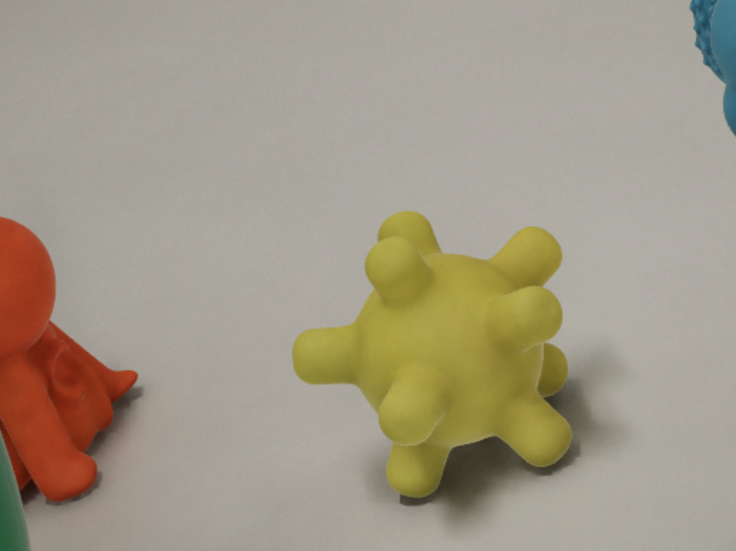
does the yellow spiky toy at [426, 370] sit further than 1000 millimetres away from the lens No.
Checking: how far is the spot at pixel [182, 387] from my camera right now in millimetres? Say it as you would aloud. Eight hundred ninety-three millimetres.
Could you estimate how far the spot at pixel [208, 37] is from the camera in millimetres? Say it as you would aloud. One thousand one hundred ninety-six millimetres.
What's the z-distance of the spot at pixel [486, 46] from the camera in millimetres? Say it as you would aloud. One thousand forty-six millimetres.
